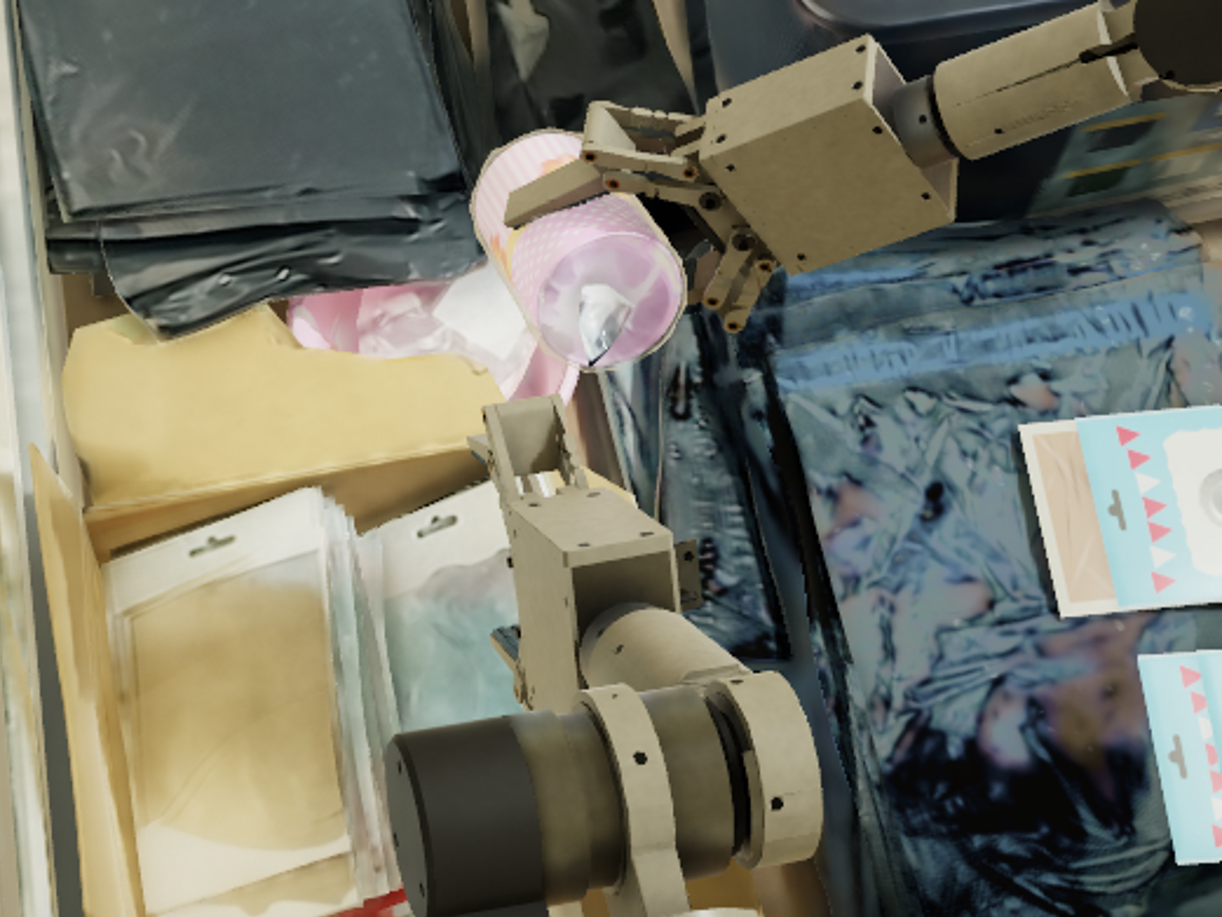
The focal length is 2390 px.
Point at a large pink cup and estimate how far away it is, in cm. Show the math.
Pixel: (627, 277)
Endpoints: (509, 291), (644, 207)
Size in the image = √((644 − 509)² + (291 − 207)²) = 159 px
Actual size ≈ 7.3 cm
Distance from the camera = focal length × actual size / size in the image = 2390 × 7.3 / 159 = 109.7 cm
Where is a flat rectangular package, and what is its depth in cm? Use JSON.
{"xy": [252, 660], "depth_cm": 133.7}
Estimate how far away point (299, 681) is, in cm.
132.3
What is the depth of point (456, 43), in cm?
159.7
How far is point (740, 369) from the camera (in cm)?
148.1
